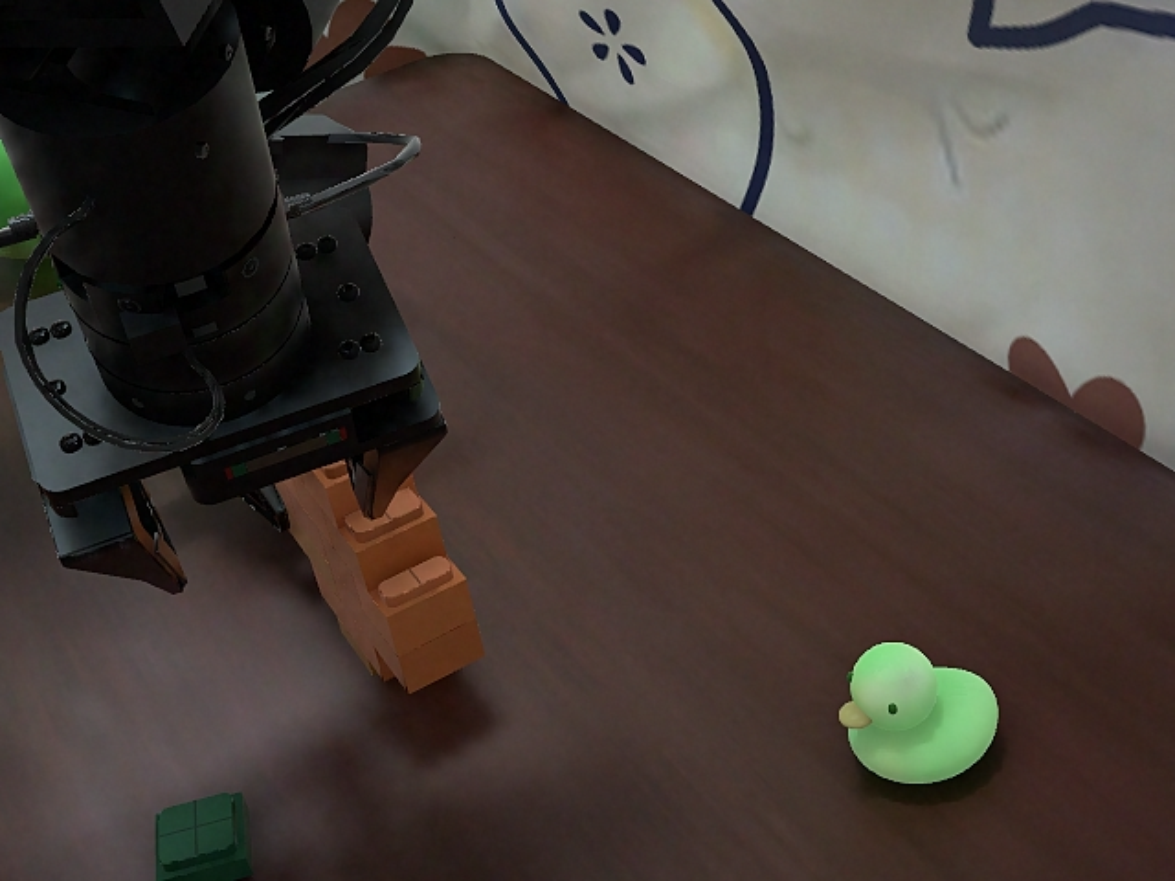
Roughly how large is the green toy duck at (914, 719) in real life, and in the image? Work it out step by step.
Physical size ≈ 5.0 cm
Edges: (850, 691), (985, 750)
Size in pixels = √((985 - 850)² + (750 - 691)²) = 147 px
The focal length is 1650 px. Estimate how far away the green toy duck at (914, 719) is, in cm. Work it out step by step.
Depth = focal length × physical size / size in pixels = 1650 × 5.0 / 147 = 56.1 cm
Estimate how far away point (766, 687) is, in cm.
60.7
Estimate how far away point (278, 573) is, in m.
0.701
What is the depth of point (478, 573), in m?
0.682
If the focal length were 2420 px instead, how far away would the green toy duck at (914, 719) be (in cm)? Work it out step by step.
Depth = focal length × physical size / size in pixels = 2420 × 5.0 / 147 = 82.3 cm
